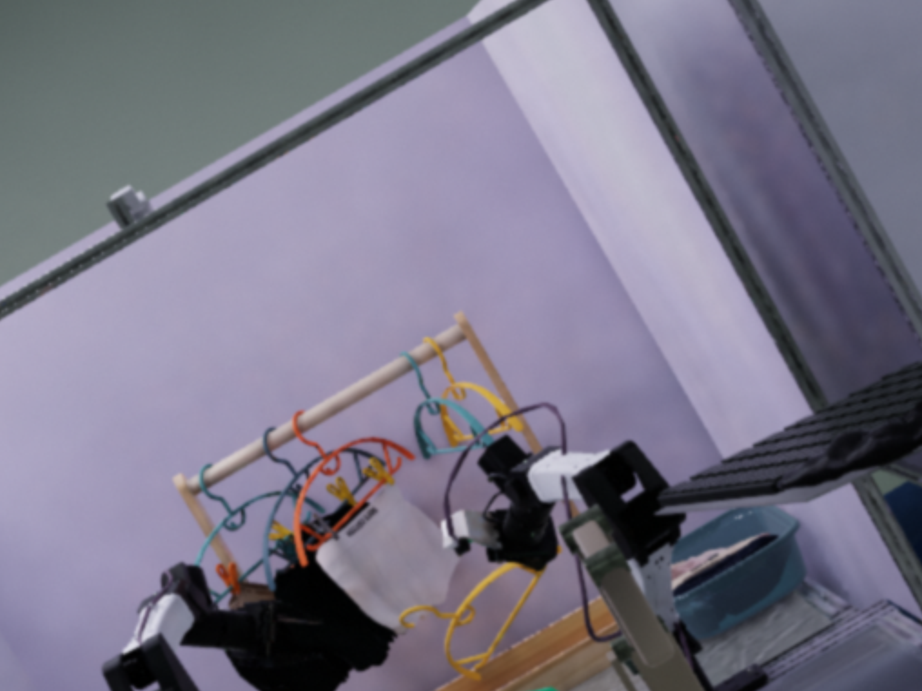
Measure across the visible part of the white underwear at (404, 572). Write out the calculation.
True size: about 20.3 cm
Opposite edges: (352, 520), (437, 605)
Size in the image = sqrt((437 - 352)^2 + (605 - 520)^2) = 120 px
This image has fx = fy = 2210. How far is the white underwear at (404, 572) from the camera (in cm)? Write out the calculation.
Depth = focal length * true size / size in the image = 2210 * 20.3 / 120 = 373.9 cm
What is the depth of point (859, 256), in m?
3.182
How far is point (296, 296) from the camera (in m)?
3.697
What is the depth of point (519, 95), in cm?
362.8
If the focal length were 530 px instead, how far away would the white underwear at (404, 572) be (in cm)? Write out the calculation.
Depth = focal length * true size / size in the image = 530 * 20.3 / 120 = 89.7 cm
